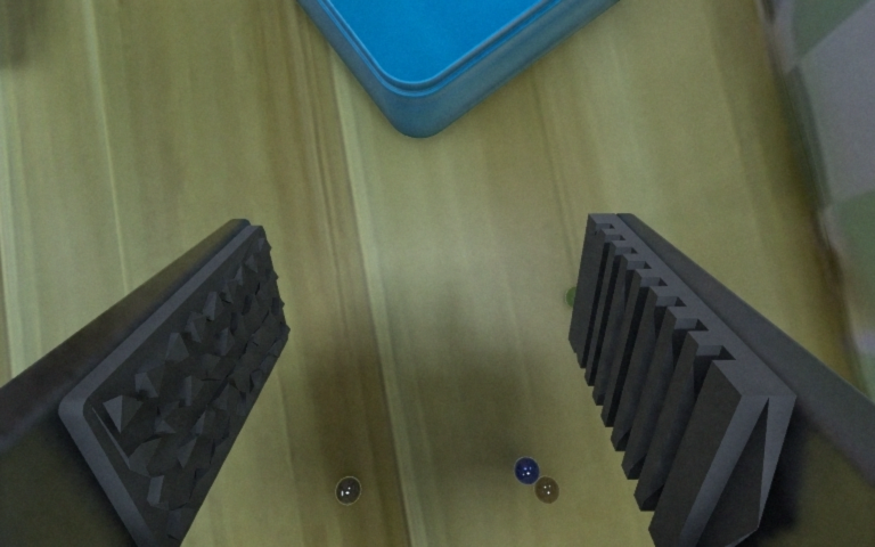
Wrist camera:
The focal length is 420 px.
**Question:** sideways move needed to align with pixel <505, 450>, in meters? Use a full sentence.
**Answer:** Taken left-right from the claw, pixel <505, 450> is located 0.04 m right.

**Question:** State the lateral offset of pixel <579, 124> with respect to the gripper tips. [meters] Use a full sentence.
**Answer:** For the fingers to line up with pixel <579, 124>, the hand should shift 0.09 m right.

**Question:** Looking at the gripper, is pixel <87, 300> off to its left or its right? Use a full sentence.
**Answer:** In the photo, pixel <87, 300> is found to the left of the gripper.

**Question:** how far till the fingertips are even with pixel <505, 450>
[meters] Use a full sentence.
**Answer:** Pixel <505, 450> lies ahead of the gripper tips, along the gripper axis, by 0.11 m.

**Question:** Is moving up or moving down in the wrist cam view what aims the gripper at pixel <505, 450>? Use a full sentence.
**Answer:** In the wrist camera frame, the gripper points at pixel <505, 450> by going down.

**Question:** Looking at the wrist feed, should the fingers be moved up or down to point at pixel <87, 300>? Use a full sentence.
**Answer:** Going by the hand-eye camera, the hand must shift toward pixel <87, 300> down.

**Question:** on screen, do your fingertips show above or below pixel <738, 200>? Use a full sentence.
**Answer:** In the camera image, the fingertips are below pixel <738, 200>.

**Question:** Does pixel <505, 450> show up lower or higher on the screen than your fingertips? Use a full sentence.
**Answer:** In the photo, pixel <505, 450> appears lower than the fingertips.

